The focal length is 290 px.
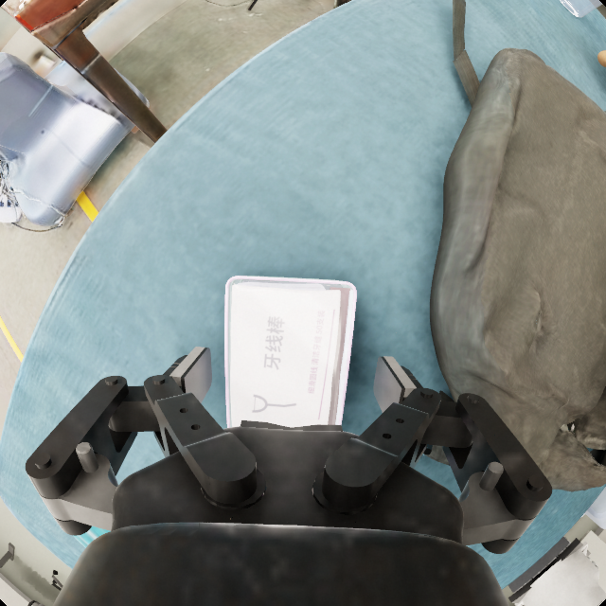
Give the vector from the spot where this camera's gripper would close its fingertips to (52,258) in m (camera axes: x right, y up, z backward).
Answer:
(-1.050, 0.218, -0.753)

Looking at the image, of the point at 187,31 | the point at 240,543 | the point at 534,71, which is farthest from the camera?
the point at 187,31

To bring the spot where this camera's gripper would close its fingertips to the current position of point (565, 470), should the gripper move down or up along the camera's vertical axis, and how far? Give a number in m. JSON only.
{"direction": "down", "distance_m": 0.133}

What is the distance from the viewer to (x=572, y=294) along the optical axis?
0.472 feet

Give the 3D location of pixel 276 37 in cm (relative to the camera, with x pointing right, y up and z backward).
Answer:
(-11.1, 109.2, -84.7)

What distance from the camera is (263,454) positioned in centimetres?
6.8

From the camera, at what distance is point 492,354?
0.129 metres

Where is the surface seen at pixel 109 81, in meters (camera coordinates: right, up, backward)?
(-0.439, 0.501, -0.422)

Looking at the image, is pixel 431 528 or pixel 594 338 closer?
pixel 431 528

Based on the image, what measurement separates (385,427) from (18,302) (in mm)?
1601

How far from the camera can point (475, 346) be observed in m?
0.130

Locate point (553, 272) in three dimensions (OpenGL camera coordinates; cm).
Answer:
(16.8, 2.1, -14.5)

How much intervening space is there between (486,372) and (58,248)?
1.379 meters

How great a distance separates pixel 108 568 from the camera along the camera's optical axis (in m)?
0.017

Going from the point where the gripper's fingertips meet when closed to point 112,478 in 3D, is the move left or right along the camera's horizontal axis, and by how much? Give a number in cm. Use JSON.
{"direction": "left", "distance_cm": 4.8}

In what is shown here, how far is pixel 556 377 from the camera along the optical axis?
150 millimetres

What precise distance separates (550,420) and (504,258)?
0.528ft

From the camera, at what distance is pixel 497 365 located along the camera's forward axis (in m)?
0.127

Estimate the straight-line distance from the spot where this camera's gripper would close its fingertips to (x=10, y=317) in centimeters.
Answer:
161.6

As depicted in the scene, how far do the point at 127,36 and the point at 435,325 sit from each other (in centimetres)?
172.9

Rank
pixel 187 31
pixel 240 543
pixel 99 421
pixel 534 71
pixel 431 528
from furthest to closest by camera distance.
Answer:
1. pixel 187 31
2. pixel 534 71
3. pixel 99 421
4. pixel 431 528
5. pixel 240 543

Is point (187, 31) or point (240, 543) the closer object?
point (240, 543)

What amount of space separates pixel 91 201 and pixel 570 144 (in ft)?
4.310

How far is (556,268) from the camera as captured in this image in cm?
14.4

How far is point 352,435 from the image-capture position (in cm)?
7.9

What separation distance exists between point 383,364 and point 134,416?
111 mm
